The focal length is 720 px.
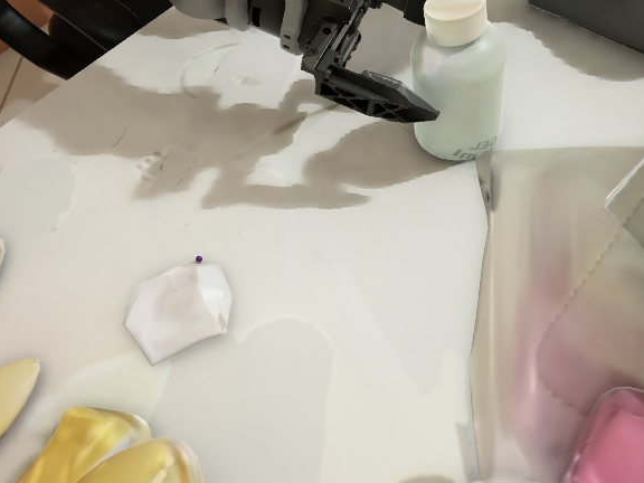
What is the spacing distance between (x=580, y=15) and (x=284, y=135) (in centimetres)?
24.5

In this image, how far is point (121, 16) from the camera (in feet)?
3.065

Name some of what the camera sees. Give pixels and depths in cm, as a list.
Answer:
- crumpled white wrapper (161, 312): 45.7 cm
- clear plastic bag (590, 312): 41.4 cm
- pale green bottle (448, 86): 44.9 cm

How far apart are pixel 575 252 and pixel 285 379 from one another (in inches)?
7.55

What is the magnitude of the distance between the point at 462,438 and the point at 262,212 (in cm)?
20.8

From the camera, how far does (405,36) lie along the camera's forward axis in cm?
58.9

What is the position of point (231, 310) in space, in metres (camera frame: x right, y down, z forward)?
(-0.058, 0.044, 0.464)

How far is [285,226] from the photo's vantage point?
0.496 meters

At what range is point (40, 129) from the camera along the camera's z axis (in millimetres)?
598

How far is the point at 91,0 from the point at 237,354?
0.661 meters

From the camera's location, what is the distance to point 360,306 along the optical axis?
45.0 cm

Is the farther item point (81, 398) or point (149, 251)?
point (149, 251)

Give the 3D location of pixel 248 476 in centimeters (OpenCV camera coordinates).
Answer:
(-4.1, 13.0, 39.9)

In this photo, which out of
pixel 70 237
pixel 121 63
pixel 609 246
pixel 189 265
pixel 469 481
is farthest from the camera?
pixel 121 63

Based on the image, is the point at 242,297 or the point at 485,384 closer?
the point at 485,384

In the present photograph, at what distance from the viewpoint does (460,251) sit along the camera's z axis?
1.514 ft

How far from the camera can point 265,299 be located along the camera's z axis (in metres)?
0.465

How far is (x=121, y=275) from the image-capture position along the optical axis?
1.626ft
